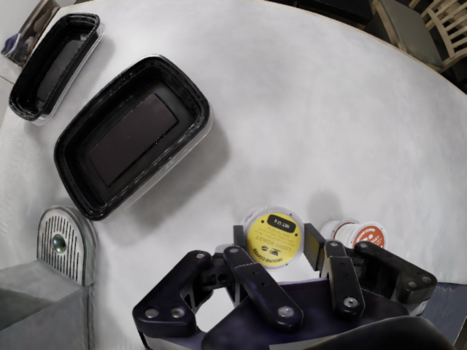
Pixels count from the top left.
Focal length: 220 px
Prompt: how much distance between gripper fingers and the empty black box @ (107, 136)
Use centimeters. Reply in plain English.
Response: Looks like 25.5 cm.

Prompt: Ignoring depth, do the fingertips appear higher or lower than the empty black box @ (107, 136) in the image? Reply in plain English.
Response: The fingertips are lower in the image.

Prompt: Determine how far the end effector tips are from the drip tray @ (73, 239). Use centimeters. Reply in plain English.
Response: approx 25.8 cm

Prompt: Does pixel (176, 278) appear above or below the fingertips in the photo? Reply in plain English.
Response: In the photo, pixel (176, 278) is below the fingertips.

